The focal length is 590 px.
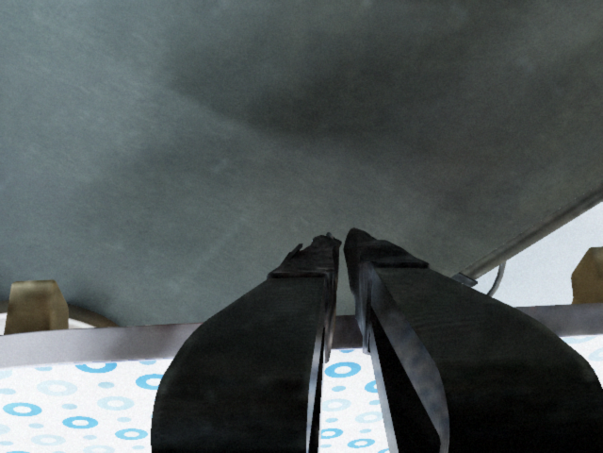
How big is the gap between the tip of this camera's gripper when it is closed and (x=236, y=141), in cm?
16.2

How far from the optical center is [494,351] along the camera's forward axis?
0.255 ft

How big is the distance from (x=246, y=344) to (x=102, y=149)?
0.791 feet

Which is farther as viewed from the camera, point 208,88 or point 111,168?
point 111,168

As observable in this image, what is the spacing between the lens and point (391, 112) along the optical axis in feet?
0.95

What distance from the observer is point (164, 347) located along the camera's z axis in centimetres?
13.7

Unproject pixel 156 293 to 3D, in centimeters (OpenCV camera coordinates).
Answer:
(-9.6, 4.5, 39.3)

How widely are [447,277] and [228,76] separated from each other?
0.19 metres

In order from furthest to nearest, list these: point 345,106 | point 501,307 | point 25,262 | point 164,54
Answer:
point 25,262 → point 345,106 → point 164,54 → point 501,307

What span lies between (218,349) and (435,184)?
25.9 cm

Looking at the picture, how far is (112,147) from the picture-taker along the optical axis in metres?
0.30

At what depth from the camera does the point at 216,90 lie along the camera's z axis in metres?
0.28

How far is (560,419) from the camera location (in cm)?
7.1

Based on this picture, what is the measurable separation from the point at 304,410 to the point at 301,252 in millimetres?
61

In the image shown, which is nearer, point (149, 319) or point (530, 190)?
point (530, 190)

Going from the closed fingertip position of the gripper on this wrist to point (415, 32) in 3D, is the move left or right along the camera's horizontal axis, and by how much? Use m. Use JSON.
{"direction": "right", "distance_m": 0.040}

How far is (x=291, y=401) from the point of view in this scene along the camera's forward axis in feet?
0.24

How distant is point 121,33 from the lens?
0.25 m

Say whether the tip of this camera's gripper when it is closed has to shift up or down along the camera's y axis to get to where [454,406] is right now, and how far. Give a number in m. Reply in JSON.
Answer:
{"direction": "down", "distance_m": 0.017}

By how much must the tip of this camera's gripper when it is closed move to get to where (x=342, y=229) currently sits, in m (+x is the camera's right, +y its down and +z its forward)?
(0.014, -0.003, 0.200)

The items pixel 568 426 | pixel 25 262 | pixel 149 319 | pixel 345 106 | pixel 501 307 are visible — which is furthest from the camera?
pixel 149 319

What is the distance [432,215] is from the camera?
34.4 cm

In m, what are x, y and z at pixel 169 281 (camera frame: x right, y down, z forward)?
(-0.086, 0.036, 0.384)

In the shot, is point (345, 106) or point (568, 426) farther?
point (345, 106)

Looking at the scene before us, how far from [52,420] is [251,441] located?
0.11m

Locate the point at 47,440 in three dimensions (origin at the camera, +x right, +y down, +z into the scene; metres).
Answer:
(-0.072, 0.060, 0.167)

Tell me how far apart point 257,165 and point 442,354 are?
0.24 meters
